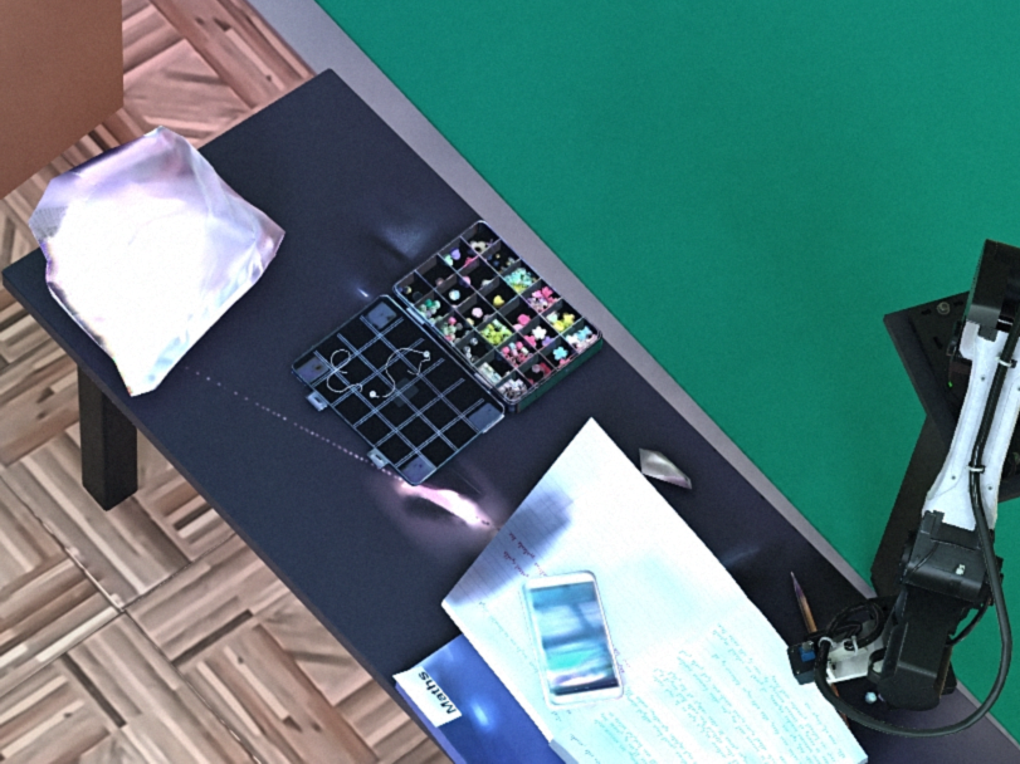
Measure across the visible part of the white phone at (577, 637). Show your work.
Physical size ≈ 7.4 cm
Opposite edges: (532, 649), (608, 630)
Apparent size = √((608 - 532)² + (649 - 630)²) = 78 px
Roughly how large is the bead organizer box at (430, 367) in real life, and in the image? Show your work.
Physical size ≈ 25.2 cm
Opposite edges: (351, 429), (545, 279)
Apparent size = √((545 - 351)² + (429 - 279)²) = 245 px
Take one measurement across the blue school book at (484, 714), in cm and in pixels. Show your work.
Physical size ≈ 8.0 cm
Opposite edges: (444, 747), (511, 694)
Apparent size = √((511 - 444)² + (747 - 694)²) = 85 px
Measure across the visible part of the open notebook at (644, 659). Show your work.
Physical size ≈ 24.1 cm
Opposite edges: (547, 740), (736, 583)
Apparent size = √((736 - 547)² + (740 - 583)²) = 246 px
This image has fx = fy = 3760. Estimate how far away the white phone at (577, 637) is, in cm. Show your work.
Depth = focal length × physical size / apparent size = 3760 × 7.4 / 78 = 356.7 cm
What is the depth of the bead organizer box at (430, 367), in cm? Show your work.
Depth = focal length × physical size / apparent size = 3760 × 25.2 / 245 = 386.7 cm
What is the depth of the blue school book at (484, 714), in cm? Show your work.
Depth = focal length × physical size / apparent size = 3760 × 8.0 / 85 = 353.9 cm
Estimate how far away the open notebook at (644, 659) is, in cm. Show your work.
Depth = focal length × physical size / apparent size = 3760 × 24.1 / 246 = 368.4 cm
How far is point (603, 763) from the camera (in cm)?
341.6
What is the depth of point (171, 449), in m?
3.575
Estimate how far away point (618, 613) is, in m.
3.497
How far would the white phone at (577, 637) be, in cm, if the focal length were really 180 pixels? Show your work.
Depth = focal length × physical size / apparent size = 180 × 7.4 / 78 = 17.1 cm
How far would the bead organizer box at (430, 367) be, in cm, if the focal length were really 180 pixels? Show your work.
Depth = focal length × physical size / apparent size = 180 × 25.2 / 245 = 18.5 cm
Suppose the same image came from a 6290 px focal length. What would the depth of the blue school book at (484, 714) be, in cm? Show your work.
Depth = focal length × physical size / apparent size = 6290 × 8.0 / 85 = 592.0 cm
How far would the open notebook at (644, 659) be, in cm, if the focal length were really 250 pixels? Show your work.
Depth = focal length × physical size / apparent size = 250 × 24.1 / 246 = 24.5 cm
